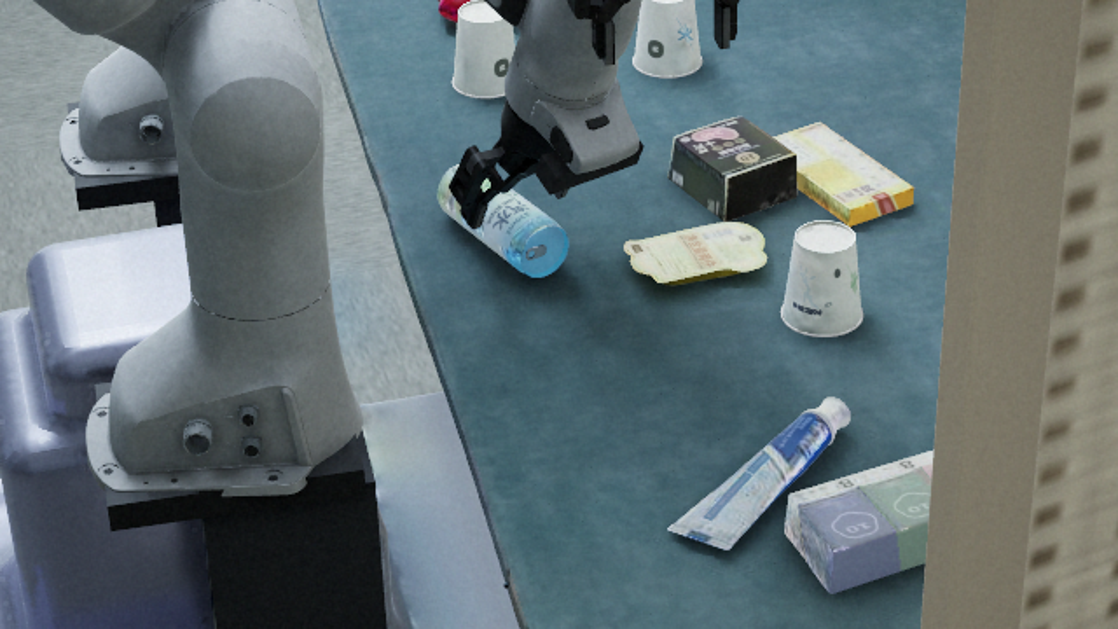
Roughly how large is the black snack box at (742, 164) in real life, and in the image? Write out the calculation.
Real size: about 11.2 cm
Edges: (678, 186), (789, 149)
Size in the image = sqrt((789 - 678)^2 + (186 - 149)^2) = 117 px
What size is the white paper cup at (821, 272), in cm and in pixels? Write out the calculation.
Real size: about 10.2 cm
Edges: (821, 220), (821, 337)
Size in the image = 337 - 220 = 117 px
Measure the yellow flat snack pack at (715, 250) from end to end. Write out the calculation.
Real size: about 12.5 cm
Edges: (634, 267), (765, 241)
Size in the image = sqrt((765 - 634)^2 + (267 - 241)^2) = 134 px
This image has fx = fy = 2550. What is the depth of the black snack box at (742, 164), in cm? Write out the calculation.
Distance = focal length * real size / size in the image = 2550 * 11.2 / 117 = 244.1 cm
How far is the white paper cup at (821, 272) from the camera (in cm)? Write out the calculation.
Distance = focal length * real size / size in the image = 2550 * 10.2 / 117 = 222.3 cm
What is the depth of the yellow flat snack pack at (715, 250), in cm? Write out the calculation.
Distance = focal length * real size / size in the image = 2550 * 12.5 / 134 = 237.9 cm
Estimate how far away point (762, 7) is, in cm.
273.2
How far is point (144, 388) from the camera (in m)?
2.006
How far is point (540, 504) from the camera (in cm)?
202.1
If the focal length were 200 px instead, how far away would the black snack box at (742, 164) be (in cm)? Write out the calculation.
Distance = focal length * real size / size in the image = 200 * 11.2 / 117 = 19.1 cm
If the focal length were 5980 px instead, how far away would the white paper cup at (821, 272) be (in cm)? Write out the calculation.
Distance = focal length * real size / size in the image = 5980 * 10.2 / 117 = 521.3 cm
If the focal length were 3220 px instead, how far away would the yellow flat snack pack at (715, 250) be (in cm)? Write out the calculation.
Distance = focal length * real size / size in the image = 3220 * 12.5 / 134 = 300.4 cm
